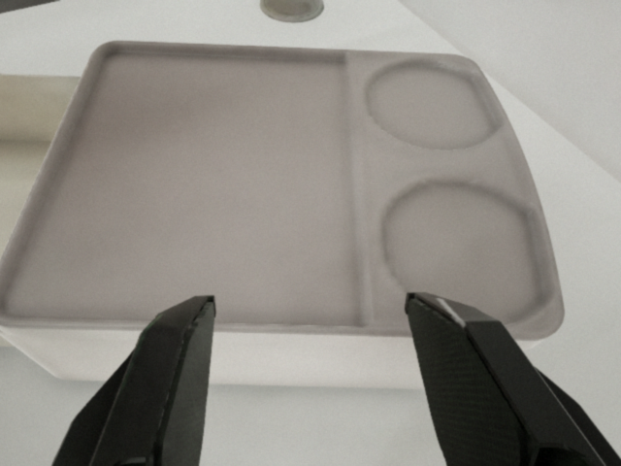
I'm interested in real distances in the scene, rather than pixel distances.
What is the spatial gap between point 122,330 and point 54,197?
0.085 meters

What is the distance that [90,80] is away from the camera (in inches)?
10.41

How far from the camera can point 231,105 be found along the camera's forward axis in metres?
0.263

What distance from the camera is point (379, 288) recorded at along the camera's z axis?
0.639 feet

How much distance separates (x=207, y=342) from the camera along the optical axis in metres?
0.094

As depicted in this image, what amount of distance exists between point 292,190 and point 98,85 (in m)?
0.140

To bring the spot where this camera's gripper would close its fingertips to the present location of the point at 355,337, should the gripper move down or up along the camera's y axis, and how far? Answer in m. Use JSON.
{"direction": "down", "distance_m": 0.025}

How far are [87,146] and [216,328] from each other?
0.433 ft

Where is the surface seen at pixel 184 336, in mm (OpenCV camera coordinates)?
(-21, 18, 76)

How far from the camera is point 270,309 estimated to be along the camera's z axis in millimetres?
191

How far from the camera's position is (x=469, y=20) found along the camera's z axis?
0.443 meters

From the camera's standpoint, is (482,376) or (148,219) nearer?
(482,376)

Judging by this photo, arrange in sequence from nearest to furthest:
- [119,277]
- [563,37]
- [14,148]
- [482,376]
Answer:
[482,376] → [119,277] → [14,148] → [563,37]

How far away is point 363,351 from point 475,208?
0.092 meters

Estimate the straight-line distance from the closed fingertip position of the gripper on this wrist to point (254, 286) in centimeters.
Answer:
9.0

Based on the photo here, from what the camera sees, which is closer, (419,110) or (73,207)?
(73,207)

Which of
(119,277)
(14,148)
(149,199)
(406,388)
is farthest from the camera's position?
(14,148)

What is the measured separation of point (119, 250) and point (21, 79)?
0.168 metres

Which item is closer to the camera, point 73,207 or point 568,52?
point 73,207

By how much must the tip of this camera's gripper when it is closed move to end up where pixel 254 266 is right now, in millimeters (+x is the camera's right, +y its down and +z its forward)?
(-26, -3, 92)

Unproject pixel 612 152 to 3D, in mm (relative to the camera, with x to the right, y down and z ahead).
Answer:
(245, -65, 373)

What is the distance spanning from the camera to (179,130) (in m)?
0.249

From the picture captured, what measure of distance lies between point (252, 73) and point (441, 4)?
283 millimetres

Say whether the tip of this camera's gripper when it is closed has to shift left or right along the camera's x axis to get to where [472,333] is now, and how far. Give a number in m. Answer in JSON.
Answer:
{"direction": "right", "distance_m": 0.027}

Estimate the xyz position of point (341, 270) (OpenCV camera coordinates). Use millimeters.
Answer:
(14, 17, 204)

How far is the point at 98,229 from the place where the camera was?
0.683 feet

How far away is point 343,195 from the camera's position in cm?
22.9
